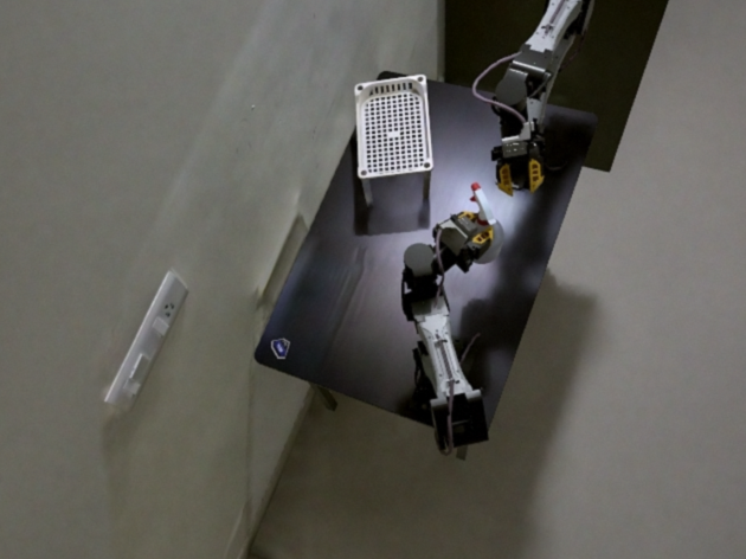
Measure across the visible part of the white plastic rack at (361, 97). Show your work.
Actual size: about 18.0 cm
Edge pixels: (357, 143), (430, 137)
Apparent size = sqrt((430 - 357)^2 + (143 - 137)^2) = 73 px
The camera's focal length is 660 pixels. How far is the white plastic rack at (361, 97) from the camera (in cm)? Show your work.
Distance = focal length * actual size / apparent size = 660 * 18.0 / 73 = 162.7 cm
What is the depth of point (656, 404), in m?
2.132
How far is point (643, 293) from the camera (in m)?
2.249
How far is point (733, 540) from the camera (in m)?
1.973
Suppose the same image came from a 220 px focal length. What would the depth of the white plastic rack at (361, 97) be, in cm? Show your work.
Distance = focal length * actual size / apparent size = 220 * 18.0 / 73 = 54.2 cm
